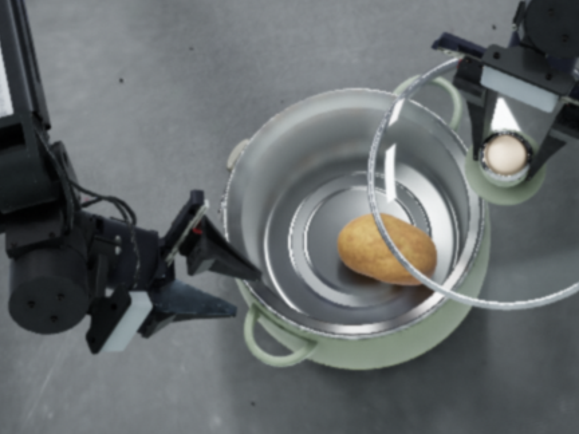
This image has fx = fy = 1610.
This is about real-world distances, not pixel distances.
- the spot at (181,204) distance from the spot at (51,291): 1.3 ft
- the spot at (515,324) depth estimate: 5.1 ft
- the spot at (320,126) distance from viewpoint: 5.0 ft
- the spot at (51,291) or the spot at (181,204) nearer camera: the spot at (51,291)
